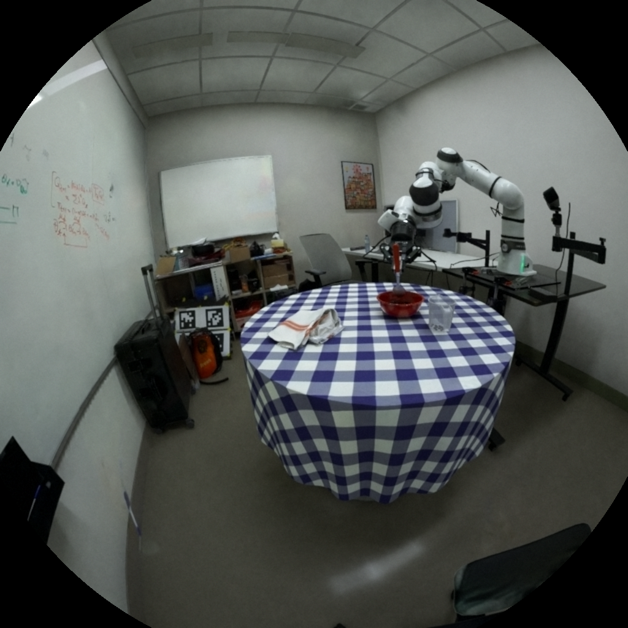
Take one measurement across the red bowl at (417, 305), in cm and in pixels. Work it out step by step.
True size ≈ 13.6 cm
Edges: (379, 303), (421, 305)
Size in the image = sqrt((421 - 379)^2 + (305 - 303)^2) = 42 px
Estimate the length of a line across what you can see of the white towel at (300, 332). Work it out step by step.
True size ≈ 18.2 cm
Edges: (281, 345), (335, 310)
Size in the image = sqrt((335 - 281)^2 + (345 - 310)^2) = 64 px
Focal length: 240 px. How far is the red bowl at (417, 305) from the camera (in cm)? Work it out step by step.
Depth = focal length * true size / size in the image = 240 * 13.6 / 42 = 77.7 cm
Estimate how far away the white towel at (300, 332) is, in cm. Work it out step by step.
Depth = focal length * true size / size in the image = 240 * 18.2 / 64 = 68.2 cm
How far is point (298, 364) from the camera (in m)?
0.549
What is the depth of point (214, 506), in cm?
78.1
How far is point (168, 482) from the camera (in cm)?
86.8
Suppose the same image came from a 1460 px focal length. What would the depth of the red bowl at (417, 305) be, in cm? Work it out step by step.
Depth = focal length * true size / size in the image = 1460 * 13.6 / 42 = 472.8 cm
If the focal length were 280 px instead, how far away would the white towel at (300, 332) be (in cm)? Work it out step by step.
Depth = focal length * true size / size in the image = 280 * 18.2 / 64 = 79.6 cm
